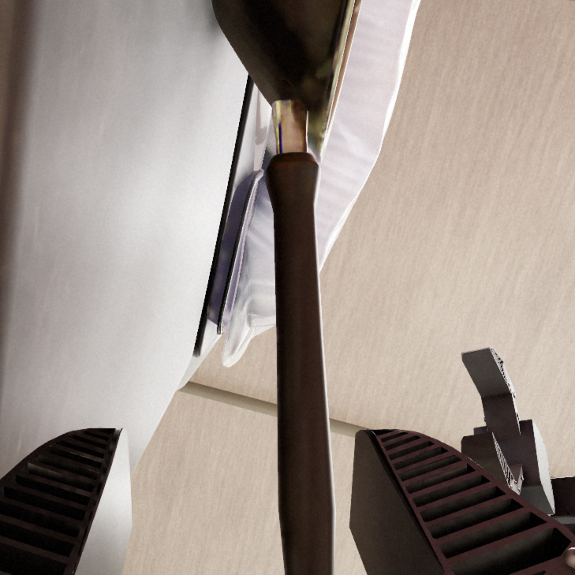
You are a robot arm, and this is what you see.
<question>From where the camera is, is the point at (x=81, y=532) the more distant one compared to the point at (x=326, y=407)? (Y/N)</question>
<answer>N</answer>
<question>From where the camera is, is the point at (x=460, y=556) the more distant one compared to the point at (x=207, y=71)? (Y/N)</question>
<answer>N</answer>
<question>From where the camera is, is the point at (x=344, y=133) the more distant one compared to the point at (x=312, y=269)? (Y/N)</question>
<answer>Y</answer>
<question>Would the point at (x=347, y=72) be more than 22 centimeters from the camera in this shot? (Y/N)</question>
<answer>Y</answer>
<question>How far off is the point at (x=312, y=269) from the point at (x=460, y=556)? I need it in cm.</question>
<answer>16.8 centimeters</answer>
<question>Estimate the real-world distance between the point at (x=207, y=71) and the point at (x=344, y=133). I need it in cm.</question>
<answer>22.4 centimeters</answer>
